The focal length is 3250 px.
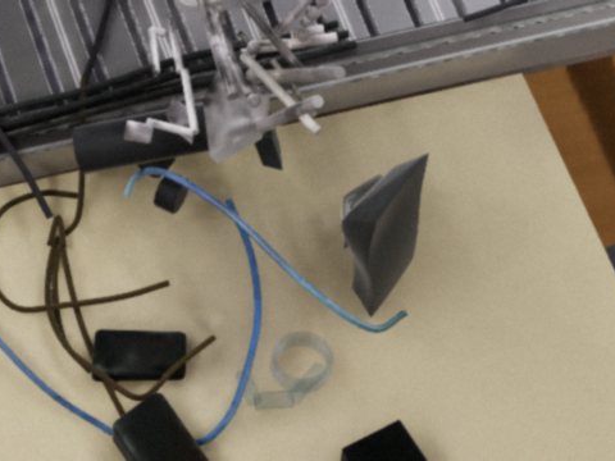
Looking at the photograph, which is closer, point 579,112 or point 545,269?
point 545,269

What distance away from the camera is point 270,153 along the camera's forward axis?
2.711m

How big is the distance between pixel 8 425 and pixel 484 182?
0.468m

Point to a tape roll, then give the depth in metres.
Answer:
[263,401], 2.610 metres

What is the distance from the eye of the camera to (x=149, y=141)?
8.715 feet

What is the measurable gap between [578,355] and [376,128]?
0.279m

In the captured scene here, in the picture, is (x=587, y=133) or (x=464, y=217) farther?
(x=587, y=133)

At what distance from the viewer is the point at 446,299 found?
2699 millimetres

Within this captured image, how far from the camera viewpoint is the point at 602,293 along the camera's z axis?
8.893ft

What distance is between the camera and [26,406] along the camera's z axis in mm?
2616

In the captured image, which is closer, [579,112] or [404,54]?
[404,54]

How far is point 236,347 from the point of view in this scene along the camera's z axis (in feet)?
8.725

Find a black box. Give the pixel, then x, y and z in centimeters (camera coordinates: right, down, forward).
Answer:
(153, 361), at (-12.5, 10.6, 263.2)

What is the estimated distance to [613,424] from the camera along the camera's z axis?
8.652ft

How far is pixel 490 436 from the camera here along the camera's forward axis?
262.4 cm

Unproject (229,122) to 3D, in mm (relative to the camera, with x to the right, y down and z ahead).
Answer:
(-64, -89, 2683)

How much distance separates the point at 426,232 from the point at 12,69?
0.380 m

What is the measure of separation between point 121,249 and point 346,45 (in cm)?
27.3

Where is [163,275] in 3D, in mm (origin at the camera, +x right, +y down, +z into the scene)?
(-119, 38, 2696)
